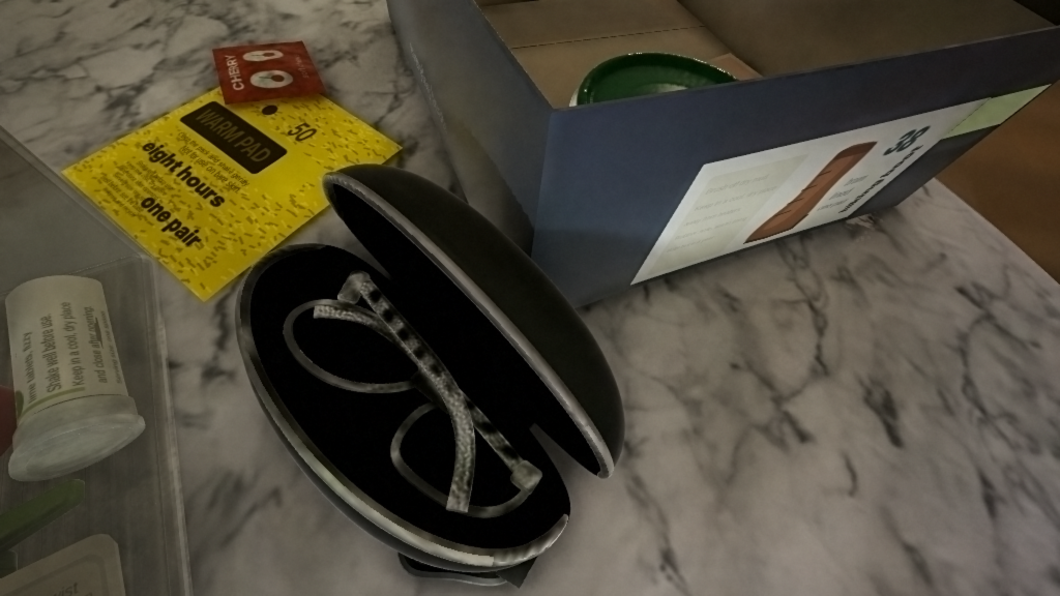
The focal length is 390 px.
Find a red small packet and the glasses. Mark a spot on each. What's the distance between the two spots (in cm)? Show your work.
Red small packet: at (289, 73), depth ≈ 26.6 cm
Glasses: at (326, 346), depth ≈ 15.9 cm
Difference across the image ≈ 19.0 cm
Depth difference = 26.6 - 15.9 = 10.7 cm
Total distance = sqrt(difference across the image^2 + depth difference^2) = sqrt(19.0^2 + 10.7^2) = 21.8 cm
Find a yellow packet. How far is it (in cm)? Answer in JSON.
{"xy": [206, 160], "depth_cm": 23.1}
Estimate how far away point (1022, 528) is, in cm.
16.7
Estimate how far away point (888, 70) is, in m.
0.127
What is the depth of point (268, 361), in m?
0.151
